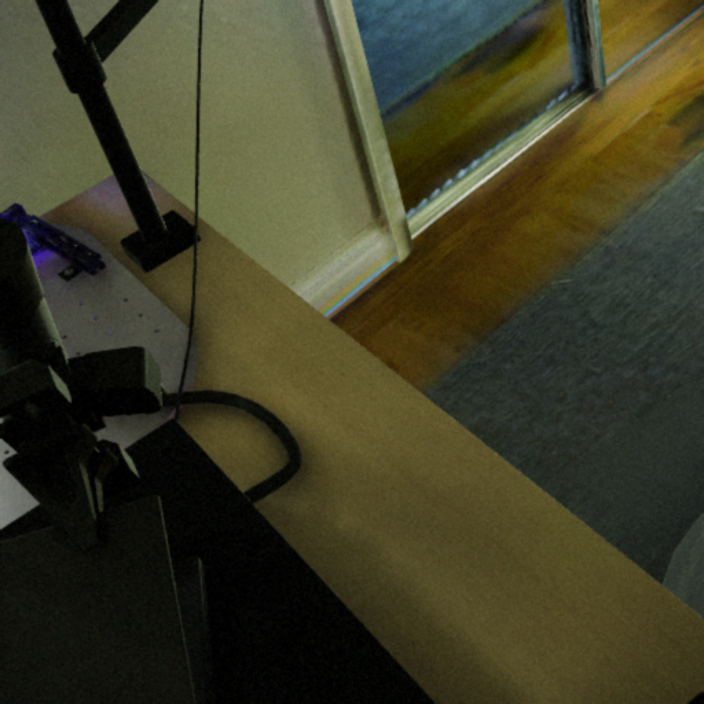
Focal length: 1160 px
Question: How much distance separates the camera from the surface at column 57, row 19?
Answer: 1.13 metres.

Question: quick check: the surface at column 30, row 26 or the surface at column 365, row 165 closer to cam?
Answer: The surface at column 30, row 26.

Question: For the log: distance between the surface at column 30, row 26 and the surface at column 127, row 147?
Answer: 0.86 metres.

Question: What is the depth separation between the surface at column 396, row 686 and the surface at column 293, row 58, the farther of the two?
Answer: 1.63 metres.

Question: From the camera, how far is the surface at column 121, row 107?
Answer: 2.15 metres.

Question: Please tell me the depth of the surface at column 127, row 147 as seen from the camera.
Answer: 1.24 metres.

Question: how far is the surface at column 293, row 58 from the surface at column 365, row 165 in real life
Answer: 0.34 metres.

